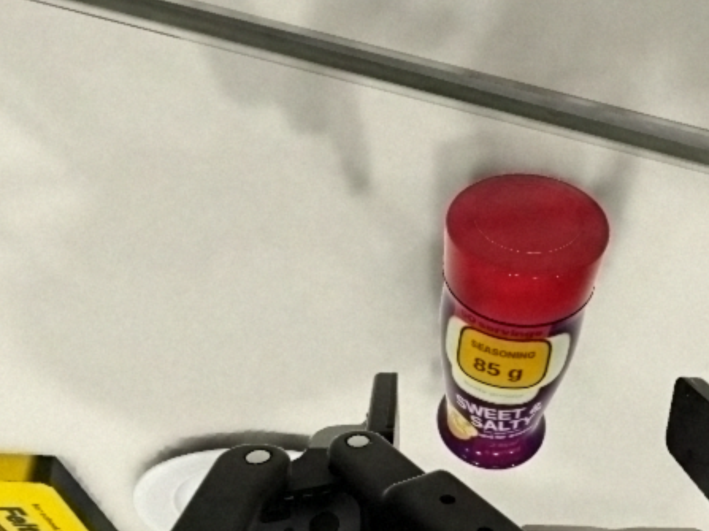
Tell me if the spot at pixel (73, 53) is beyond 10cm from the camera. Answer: yep
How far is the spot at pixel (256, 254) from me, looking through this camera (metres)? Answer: The spot at pixel (256, 254) appears at a camera distance of 0.226m.
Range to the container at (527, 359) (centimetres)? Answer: From the lens, the container at (527, 359) is about 17.9cm away.
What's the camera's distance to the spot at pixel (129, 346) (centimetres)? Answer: The spot at pixel (129, 346) is at a depth of 27.2cm.
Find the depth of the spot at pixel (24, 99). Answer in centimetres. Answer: The estimated depth of the spot at pixel (24, 99) from the camera is 19.1cm.
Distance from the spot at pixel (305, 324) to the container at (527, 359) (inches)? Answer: The distance from the container at (527, 359) to the spot at pixel (305, 324) is 4.2in.
